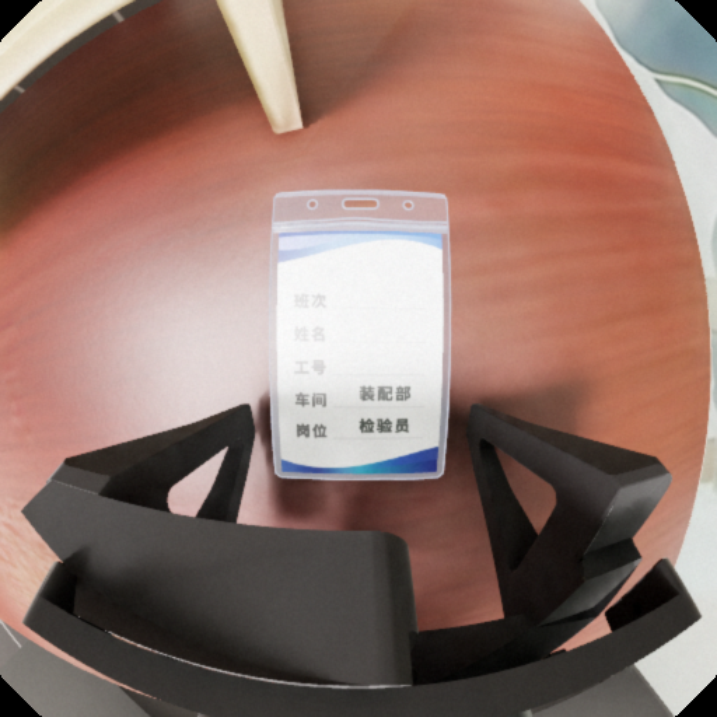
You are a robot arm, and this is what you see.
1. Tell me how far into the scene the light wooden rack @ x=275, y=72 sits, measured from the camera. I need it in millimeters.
about 80mm
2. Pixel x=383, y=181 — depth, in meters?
about 0.122m
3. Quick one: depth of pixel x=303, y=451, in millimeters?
about 128mm
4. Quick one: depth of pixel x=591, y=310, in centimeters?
about 12.6cm
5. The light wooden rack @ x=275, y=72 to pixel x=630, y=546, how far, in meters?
about 0.170m
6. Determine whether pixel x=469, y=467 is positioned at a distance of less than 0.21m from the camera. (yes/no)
yes
